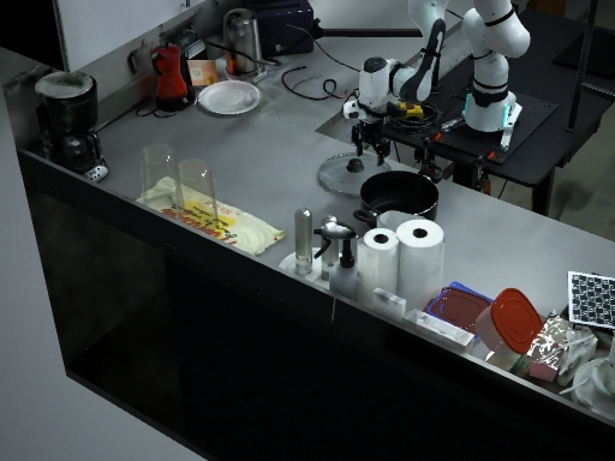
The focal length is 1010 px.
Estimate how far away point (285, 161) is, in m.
3.445
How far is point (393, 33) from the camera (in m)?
3.613
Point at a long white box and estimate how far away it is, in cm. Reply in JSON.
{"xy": [460, 339], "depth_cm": 257.4}
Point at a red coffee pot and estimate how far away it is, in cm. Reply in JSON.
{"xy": [162, 53], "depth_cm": 358.7}
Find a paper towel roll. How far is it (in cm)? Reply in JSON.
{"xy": [419, 286], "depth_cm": 269.9}
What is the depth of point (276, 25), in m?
3.945
